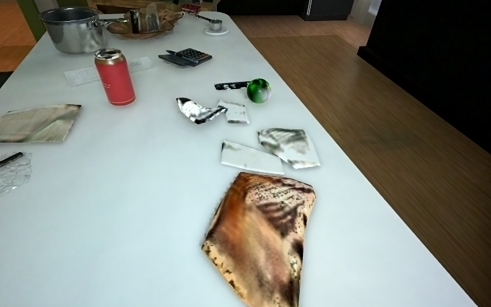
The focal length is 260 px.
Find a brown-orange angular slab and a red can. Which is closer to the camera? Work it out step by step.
Brown-orange angular slab: at (248, 246), depth ~ 36.9 cm
Red can: at (108, 66), depth ~ 57.0 cm
Comparison: 36.9 < 57.0
Closer: brown-orange angular slab
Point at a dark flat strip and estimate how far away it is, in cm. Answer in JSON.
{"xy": [241, 84], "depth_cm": 74.9}
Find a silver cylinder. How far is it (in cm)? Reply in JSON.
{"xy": [136, 26], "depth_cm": 96.5}
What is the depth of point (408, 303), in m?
0.338
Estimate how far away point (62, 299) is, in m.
0.324
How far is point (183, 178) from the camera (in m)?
0.481
